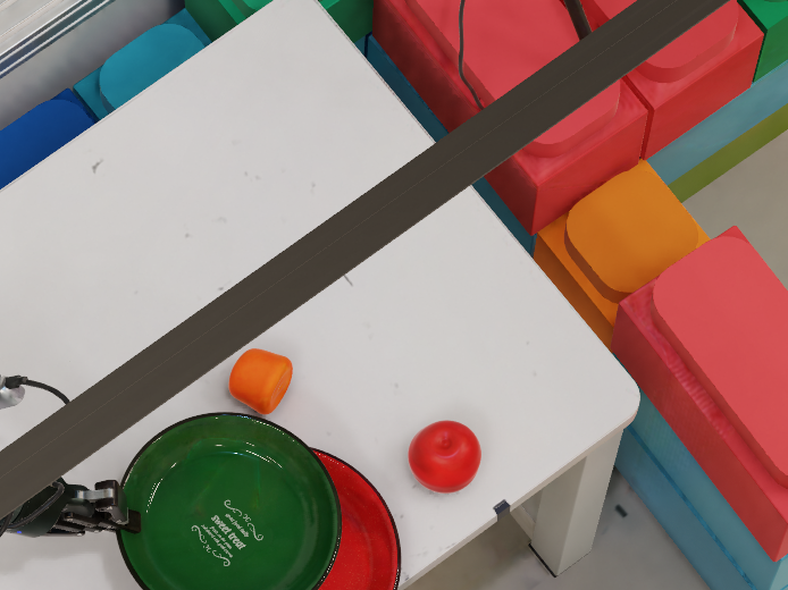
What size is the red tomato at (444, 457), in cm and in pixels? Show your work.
Actual size ≈ 7.6 cm
Edge pixels: (444, 419), (444, 493)
Size in pixels = 493 - 419 = 74 px
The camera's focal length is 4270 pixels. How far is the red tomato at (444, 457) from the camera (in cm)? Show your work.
Depth = focal length · actual size / size in pixels = 4270 · 7.6 / 74 = 438.5 cm
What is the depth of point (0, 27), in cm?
457.5
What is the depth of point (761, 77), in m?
4.792
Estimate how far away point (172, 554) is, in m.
4.272
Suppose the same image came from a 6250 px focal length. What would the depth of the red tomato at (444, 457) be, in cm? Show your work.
Depth = focal length · actual size / size in pixels = 6250 · 7.6 / 74 = 641.9 cm
